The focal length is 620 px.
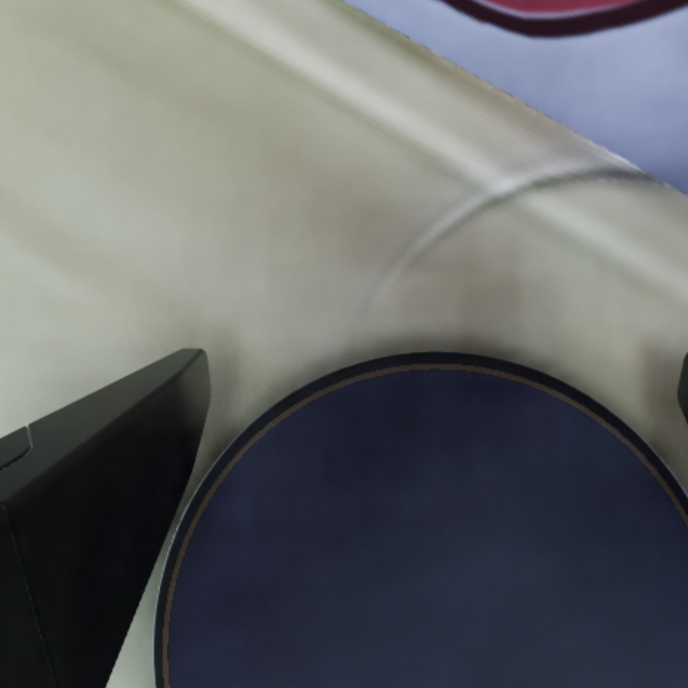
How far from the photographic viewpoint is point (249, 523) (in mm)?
127

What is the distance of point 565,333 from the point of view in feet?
0.416

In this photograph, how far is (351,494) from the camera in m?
0.125

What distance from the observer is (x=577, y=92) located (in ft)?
0.387

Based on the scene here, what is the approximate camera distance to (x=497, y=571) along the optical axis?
4.84 inches

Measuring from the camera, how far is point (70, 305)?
0.445ft

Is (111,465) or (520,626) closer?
(111,465)

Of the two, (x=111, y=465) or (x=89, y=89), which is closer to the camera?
(x=111, y=465)

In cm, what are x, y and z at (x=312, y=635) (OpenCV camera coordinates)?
(-0.6, 5.5, 12.6)

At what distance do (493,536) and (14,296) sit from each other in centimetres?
11.2

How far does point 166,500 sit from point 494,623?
0.225 ft

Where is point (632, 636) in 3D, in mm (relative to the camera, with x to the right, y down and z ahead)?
(55, 55, 121)

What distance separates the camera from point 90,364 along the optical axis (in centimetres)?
13.5

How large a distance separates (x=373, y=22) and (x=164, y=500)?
4.15 inches

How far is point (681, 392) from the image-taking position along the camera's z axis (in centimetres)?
10.7
